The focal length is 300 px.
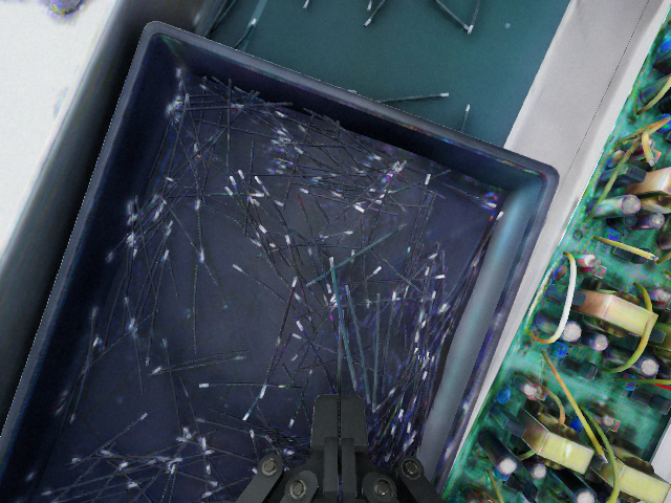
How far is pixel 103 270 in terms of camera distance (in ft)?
0.429

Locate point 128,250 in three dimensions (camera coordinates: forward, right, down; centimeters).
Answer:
(13.5, -9.3, 0.0)

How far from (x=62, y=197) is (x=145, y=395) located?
9.2 cm

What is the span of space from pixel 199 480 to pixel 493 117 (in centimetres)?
22.0

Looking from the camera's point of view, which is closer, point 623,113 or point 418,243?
point 418,243

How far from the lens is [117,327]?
0.457 ft

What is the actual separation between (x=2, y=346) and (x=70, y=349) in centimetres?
2.3

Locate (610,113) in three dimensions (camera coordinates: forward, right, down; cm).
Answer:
(15.3, 14.0, -7.0)

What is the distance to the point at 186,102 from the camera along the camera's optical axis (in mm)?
131

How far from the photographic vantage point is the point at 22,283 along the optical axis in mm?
119

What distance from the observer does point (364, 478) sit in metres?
0.083

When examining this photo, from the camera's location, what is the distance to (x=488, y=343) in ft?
0.379

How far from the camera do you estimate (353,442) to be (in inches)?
3.61

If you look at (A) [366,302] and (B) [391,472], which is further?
(A) [366,302]

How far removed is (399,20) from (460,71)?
38 mm

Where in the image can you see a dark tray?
[137, 149]

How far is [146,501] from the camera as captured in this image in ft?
0.461

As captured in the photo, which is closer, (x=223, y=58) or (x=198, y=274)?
(x=223, y=58)
